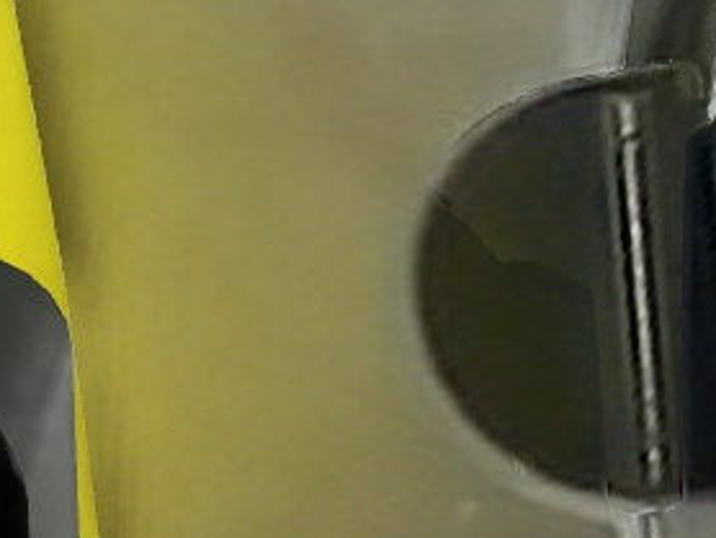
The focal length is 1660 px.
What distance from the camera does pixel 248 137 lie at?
0.27 m

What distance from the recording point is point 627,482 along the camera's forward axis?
0.871 ft

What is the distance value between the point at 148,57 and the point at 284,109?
0.03 meters

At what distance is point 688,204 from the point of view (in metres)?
0.26

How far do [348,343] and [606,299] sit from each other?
42mm

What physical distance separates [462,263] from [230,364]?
0.04m

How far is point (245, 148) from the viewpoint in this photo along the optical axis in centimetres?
27.1

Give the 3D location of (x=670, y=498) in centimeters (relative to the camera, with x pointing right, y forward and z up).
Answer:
(4.9, 26.6, -3.6)

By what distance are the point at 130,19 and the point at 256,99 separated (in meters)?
0.03

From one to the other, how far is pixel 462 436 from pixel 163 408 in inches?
1.98

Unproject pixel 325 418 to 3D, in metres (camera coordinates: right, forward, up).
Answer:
(-0.005, 0.274, -0.024)

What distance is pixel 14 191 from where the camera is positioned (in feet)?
0.85

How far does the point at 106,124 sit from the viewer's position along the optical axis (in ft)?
0.90

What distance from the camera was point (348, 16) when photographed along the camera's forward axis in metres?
0.27

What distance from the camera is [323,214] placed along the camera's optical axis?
270mm

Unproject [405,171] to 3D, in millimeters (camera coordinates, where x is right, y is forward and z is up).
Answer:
(8, 267, 16)

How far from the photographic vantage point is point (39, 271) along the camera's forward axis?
10.46 inches

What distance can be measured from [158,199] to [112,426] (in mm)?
40
